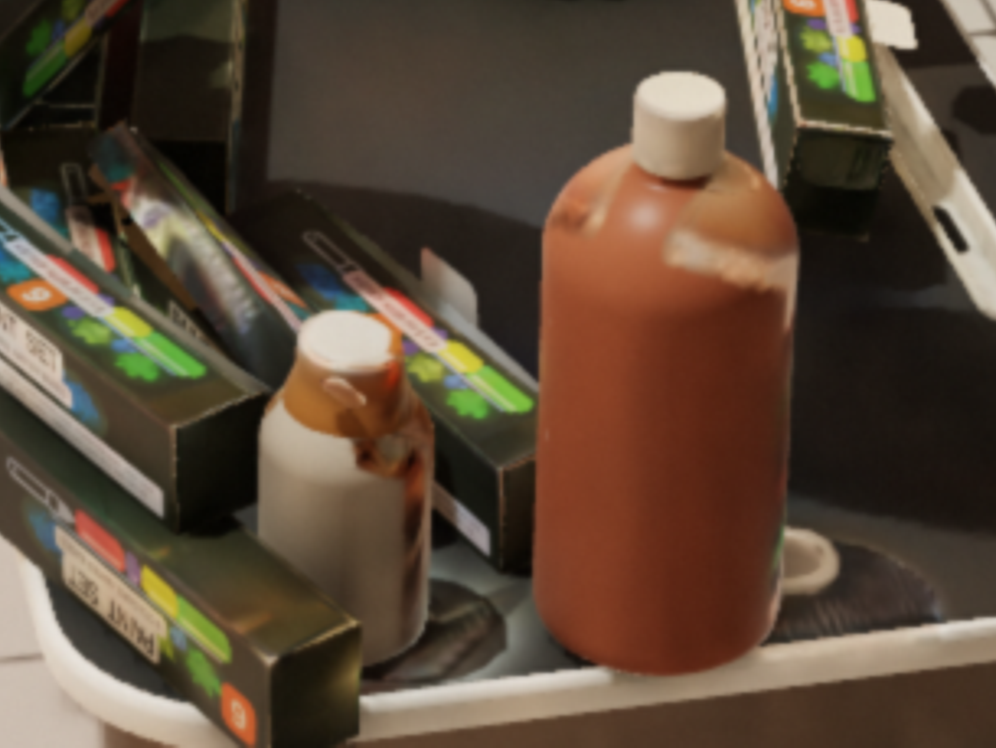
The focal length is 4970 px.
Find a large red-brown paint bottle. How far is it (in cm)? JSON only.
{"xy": [671, 449], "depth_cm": 149.8}
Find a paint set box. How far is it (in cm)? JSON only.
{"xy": [31, 282], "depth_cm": 158.3}
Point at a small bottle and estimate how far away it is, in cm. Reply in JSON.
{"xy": [377, 494], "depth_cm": 151.0}
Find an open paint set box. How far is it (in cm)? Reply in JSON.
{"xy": [795, 21], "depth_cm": 176.6}
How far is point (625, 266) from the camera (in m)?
1.473
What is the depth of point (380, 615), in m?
1.535
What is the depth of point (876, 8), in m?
1.791
